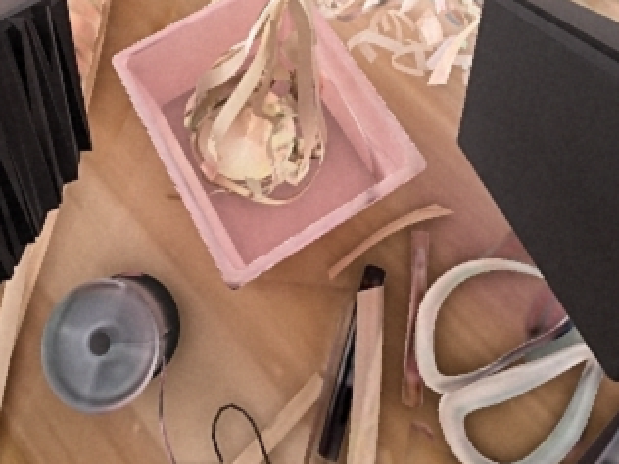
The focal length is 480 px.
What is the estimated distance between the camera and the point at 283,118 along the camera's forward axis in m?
0.248

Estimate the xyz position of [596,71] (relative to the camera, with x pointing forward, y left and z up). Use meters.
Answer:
(0.048, -0.029, 0.017)

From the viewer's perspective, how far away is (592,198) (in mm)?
53

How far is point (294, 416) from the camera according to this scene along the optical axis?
0.812ft

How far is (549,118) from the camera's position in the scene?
0.190 feet

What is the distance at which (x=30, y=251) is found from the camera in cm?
23.5

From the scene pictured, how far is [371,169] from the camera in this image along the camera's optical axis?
0.248 meters

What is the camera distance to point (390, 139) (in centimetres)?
19.6

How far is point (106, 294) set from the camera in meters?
0.206

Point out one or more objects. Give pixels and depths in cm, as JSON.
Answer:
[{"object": "thread spool", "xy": [98, 329], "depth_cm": 20.4}, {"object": "white scissors", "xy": [480, 392], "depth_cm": 24.2}]
